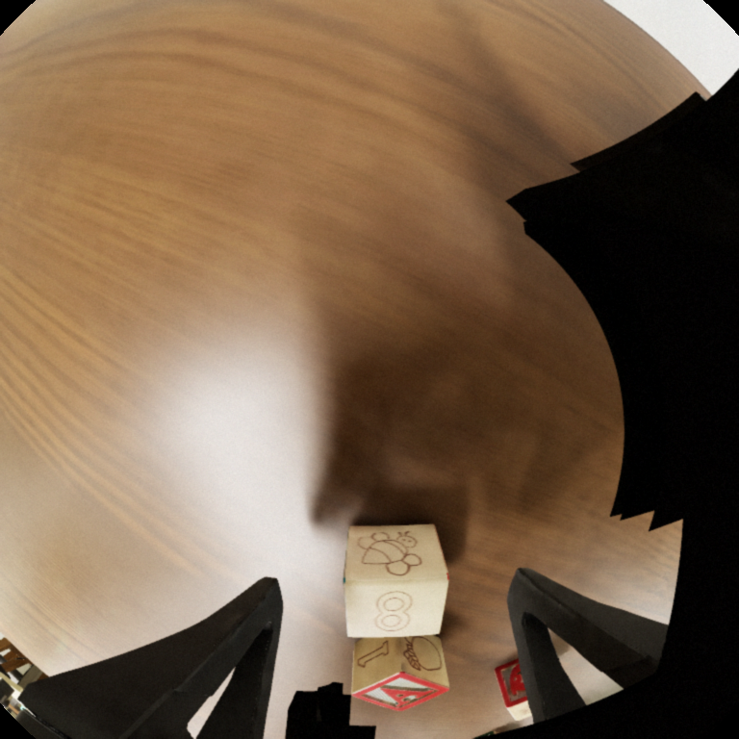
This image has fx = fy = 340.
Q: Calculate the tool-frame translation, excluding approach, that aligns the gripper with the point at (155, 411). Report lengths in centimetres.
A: 8.6 cm to the left, 5.0 cm up
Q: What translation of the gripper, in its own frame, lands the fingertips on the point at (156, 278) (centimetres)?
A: 8.2 cm to the left, 9.7 cm up, 2.8 cm forward
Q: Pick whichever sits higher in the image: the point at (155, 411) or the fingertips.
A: the point at (155, 411)
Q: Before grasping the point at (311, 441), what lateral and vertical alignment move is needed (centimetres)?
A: 2.7 cm to the left, 4.2 cm up
